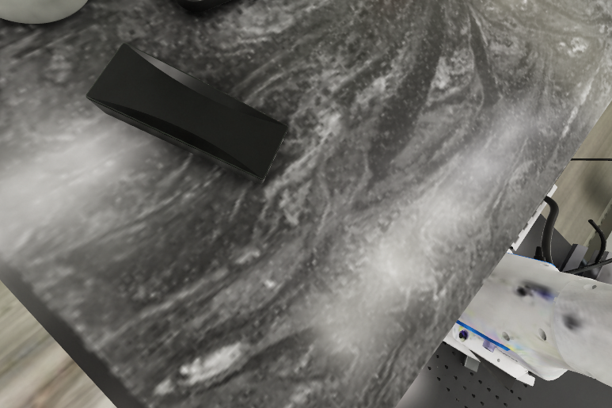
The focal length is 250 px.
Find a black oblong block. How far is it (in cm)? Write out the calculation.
Pixel: (235, 136)
Edge pixels: (102, 71), (274, 157)
Size in the image = sqrt((274 - 102)**2 + (157 - 71)**2) = 192 px
Actual size ~ 11.9 cm
Distance from the camera = focal length * actual size / size in the image = 250 * 11.9 / 192 = 15.5 cm
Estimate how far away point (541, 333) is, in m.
0.30
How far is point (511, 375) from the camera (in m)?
0.41
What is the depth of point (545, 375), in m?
0.35
